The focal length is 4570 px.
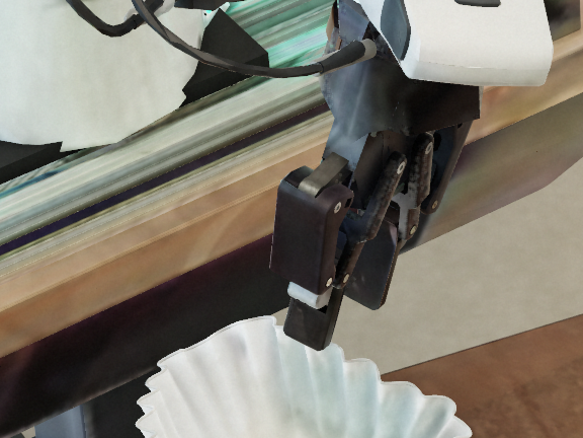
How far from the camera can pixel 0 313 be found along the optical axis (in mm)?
2223

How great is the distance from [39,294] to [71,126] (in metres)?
0.084

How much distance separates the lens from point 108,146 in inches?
89.12

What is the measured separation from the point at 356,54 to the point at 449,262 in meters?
1.506

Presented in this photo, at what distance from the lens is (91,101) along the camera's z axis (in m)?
2.233

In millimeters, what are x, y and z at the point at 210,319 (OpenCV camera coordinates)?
(-41, 51, 2315)

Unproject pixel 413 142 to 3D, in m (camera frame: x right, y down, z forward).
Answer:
(0.055, -0.034, 2.054)

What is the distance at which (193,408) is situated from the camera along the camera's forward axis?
216.7cm

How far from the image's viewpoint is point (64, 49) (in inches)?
87.21

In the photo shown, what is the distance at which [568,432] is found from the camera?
7.105ft

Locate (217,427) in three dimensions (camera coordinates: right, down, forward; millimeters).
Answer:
(-35, 99, 2166)

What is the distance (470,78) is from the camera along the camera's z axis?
1.936 metres

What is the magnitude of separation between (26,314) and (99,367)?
72 millimetres

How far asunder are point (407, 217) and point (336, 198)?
96 mm

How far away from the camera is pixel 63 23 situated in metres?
2.208

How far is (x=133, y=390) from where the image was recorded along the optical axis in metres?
2.339
